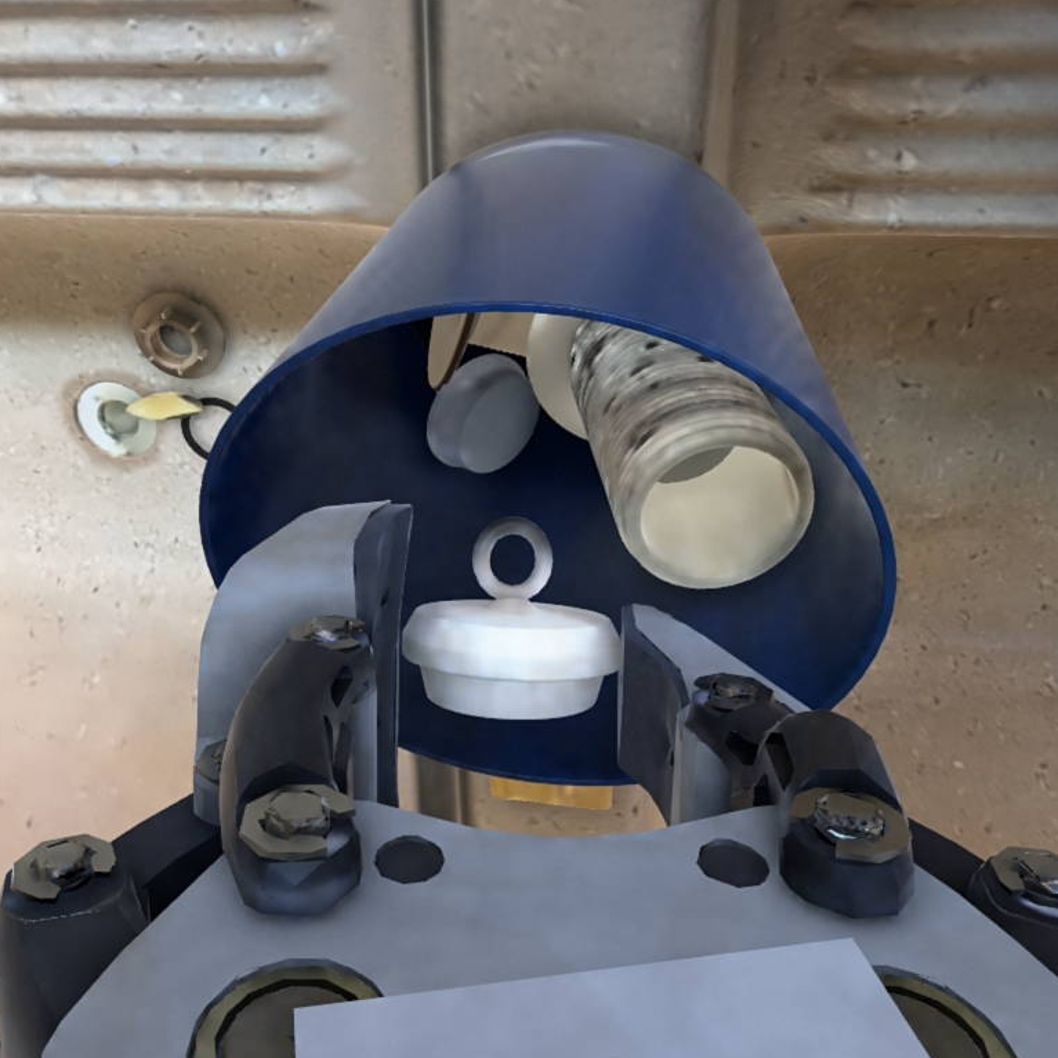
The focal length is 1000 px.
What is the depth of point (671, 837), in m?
0.08
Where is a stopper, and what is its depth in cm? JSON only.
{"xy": [558, 645], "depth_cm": 14.3}
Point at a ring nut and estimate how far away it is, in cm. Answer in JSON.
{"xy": [206, 341], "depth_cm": 62.1}
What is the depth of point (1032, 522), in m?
0.59
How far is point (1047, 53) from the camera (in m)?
0.30
